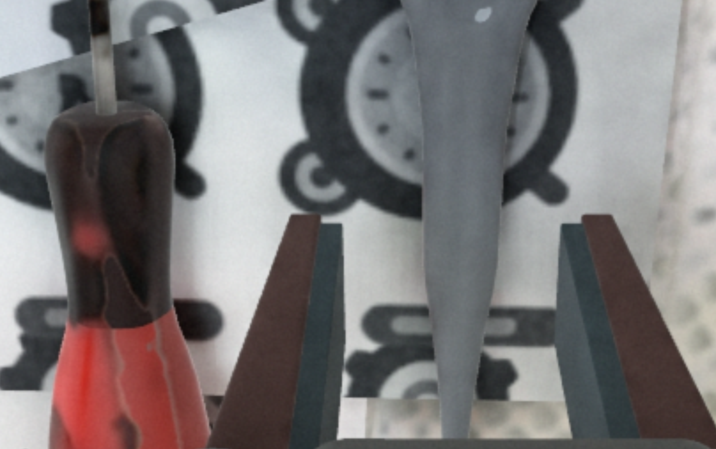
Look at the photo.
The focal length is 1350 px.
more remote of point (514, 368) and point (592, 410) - point (514, 368)
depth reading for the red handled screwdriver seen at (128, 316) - 21 centimetres
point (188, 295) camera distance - 23 centimetres
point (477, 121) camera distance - 21 centimetres
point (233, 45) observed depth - 21 centimetres
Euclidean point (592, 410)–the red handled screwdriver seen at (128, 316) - 9 centimetres
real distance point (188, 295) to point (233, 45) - 5 centimetres
